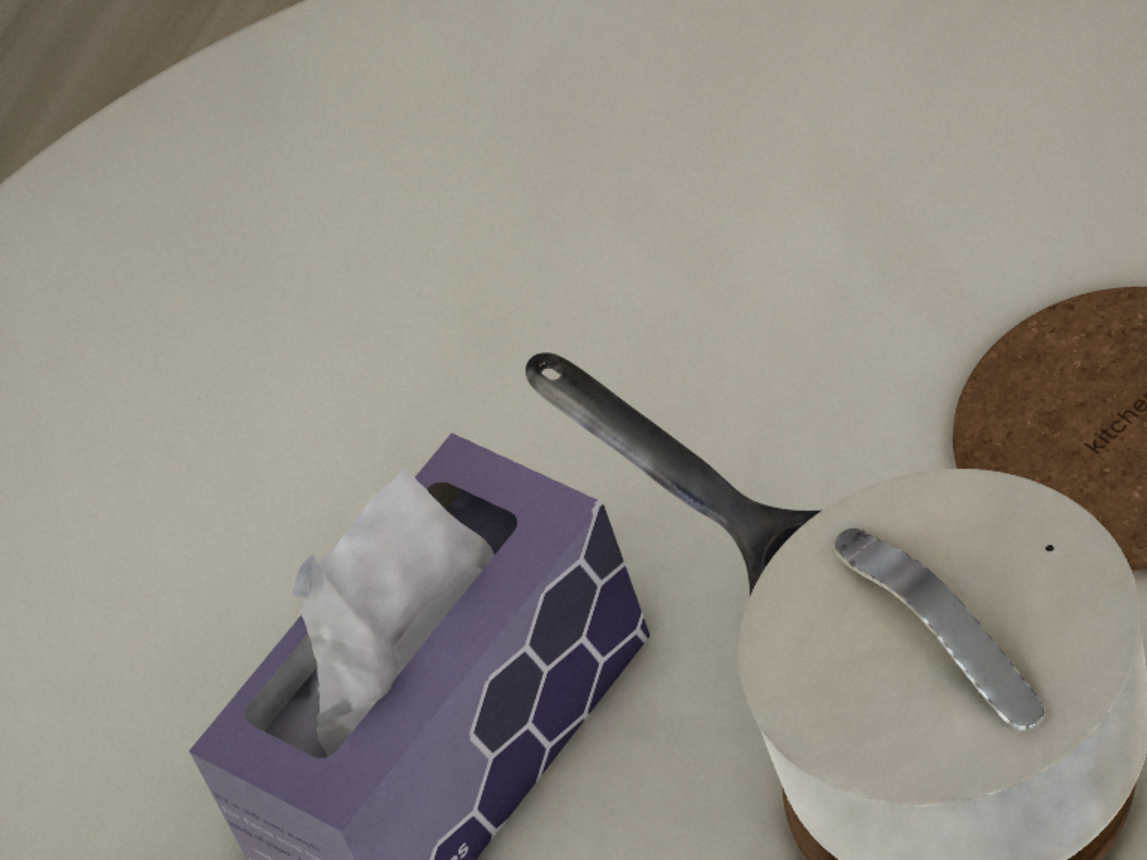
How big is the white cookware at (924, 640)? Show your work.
True span ≈ 20.3 cm
Opposite edges: (742, 686), (1136, 588)
Span in pixels = √((1136 - 742)² + (686 - 588)²) = 406 px
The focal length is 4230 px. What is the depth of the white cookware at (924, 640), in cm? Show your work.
Distance = focal length · true span / span in pixels = 4230 · 20.3 / 406 = 211.5 cm
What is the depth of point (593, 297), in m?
2.449
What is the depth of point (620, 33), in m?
2.571
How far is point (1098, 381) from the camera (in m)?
2.335
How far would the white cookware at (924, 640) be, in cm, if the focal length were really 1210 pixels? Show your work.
Distance = focal length · true span / span in pixels = 1210 · 20.3 / 406 = 60.5 cm
